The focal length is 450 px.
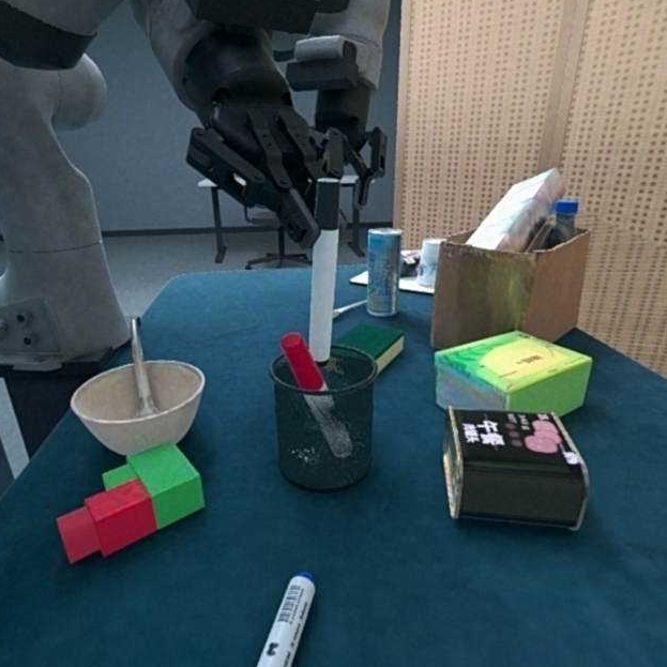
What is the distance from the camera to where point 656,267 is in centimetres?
118.1

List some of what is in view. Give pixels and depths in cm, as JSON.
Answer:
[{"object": "white bowl", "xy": [116, 405], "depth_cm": 45.9}, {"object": "black marker", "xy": [321, 291], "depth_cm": 33.1}, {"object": "silver spoon", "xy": [136, 346], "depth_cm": 47.8}, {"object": "black pen holder", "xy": [302, 470], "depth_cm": 37.0}, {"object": "black tin can", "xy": [486, 471], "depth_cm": 32.2}]

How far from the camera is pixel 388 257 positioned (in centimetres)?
72.3

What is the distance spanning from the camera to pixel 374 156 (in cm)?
59.5

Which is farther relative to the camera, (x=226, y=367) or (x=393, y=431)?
(x=226, y=367)

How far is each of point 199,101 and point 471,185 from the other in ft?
4.354

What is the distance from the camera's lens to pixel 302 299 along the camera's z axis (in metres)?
0.856

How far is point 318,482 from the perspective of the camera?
0.370m

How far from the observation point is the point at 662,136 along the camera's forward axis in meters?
1.107

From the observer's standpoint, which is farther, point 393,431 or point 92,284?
point 92,284

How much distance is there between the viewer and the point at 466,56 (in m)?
1.388

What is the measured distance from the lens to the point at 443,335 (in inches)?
24.54

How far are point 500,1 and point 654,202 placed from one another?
0.717 m

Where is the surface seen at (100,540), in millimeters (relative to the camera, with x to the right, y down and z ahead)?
(-160, 142, 311)

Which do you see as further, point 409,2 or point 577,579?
point 409,2

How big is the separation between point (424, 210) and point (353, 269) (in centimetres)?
68.9

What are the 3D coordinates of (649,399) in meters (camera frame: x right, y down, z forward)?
(0.352, 0.074, 0.508)

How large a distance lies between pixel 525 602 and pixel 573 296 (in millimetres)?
497
